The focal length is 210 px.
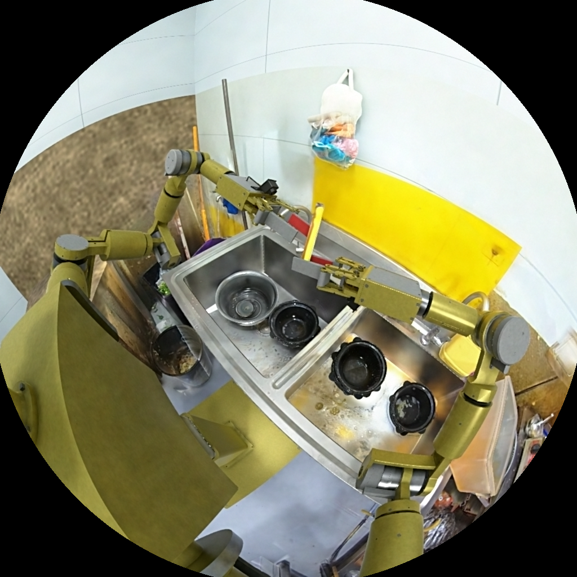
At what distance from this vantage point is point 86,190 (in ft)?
2.306

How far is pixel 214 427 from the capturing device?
1.671 feet

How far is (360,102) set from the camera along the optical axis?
0.362 m

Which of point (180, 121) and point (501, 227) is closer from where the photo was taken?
point (501, 227)

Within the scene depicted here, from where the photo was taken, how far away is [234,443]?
0.550 meters

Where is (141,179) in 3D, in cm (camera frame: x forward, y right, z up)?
(97.0, -96.2, 71.4)

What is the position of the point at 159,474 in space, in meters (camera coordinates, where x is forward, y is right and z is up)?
(0.110, -0.124, -0.178)

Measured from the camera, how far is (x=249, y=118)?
2.295ft

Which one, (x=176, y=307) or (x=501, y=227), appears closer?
(x=501, y=227)

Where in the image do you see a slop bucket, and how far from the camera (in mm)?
(182, 351), 1204 mm

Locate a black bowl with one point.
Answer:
(301, 319)

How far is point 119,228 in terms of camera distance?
103.2 centimetres

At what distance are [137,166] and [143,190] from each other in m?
0.184

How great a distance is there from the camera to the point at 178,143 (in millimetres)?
999

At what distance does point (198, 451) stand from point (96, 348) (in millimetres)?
228

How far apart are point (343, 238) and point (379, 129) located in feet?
1.336

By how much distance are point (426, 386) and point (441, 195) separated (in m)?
0.666

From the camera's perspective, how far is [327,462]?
35.1cm

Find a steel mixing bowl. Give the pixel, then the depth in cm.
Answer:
(257, 289), 99.0 cm

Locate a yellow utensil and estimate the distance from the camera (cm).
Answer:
(318, 216), 32.0 cm

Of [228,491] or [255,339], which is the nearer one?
[228,491]
